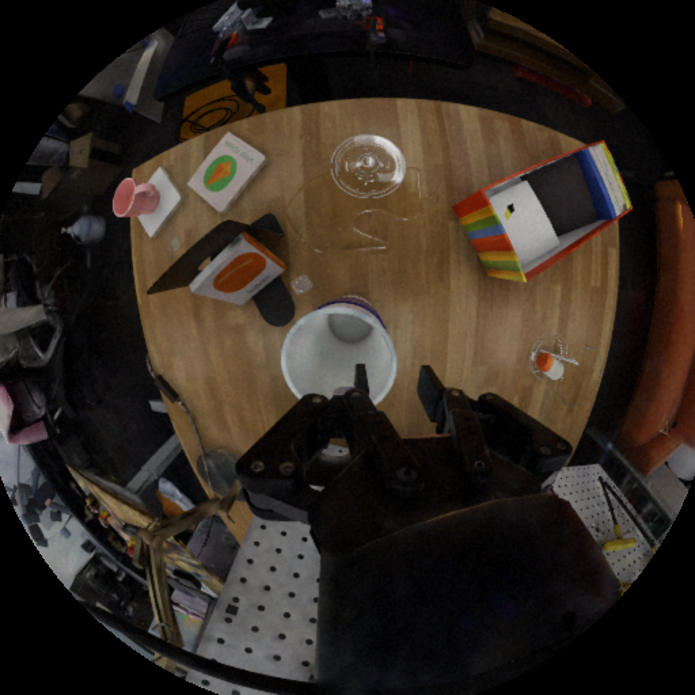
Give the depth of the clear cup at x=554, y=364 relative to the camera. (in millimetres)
267 millimetres
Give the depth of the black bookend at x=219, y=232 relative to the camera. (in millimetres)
181 millimetres
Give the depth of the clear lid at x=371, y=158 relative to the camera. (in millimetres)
247 millimetres
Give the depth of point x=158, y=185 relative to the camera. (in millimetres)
279 millimetres
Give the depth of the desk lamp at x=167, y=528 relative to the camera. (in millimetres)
277 millimetres
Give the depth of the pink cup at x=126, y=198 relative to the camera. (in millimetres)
251 millimetres
